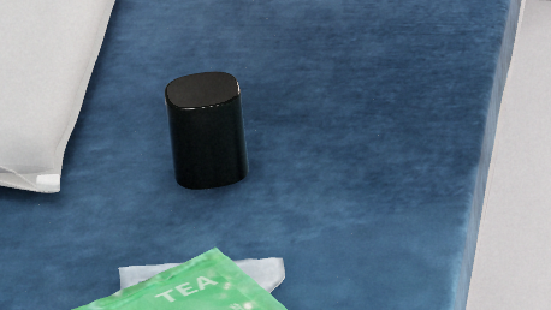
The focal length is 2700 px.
### I'm checking: the spot at (202, 144) further than 3 meters from the camera?
no

### Compute the depth of the spot at (434, 236) in camera coordinates. Roughly is fine.
around 1.3 meters

### Estimate the distance between the camera and the black cylinder at (195, 148). Roughly is fine.
around 1.3 meters

### I need to know: is the spot at (337, 309) over 0.51 meters from the camera?
yes

### The spot at (323, 198): more than 0.76 meters from the lens or not?
yes

### Compute the depth of the spot at (425, 83) in camera coordinates. Roughly is fine.
around 1.4 meters

